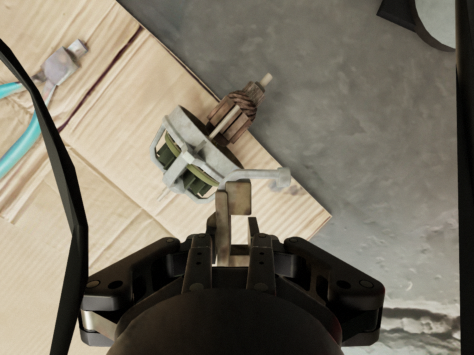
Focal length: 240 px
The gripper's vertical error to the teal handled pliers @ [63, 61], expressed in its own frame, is 16.2cm up.
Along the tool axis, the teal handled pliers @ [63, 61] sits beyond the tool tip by 12.7cm.
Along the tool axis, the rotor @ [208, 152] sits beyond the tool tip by 3.1cm.
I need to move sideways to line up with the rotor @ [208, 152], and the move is 2.3cm to the left.
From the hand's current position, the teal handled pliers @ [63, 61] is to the left.
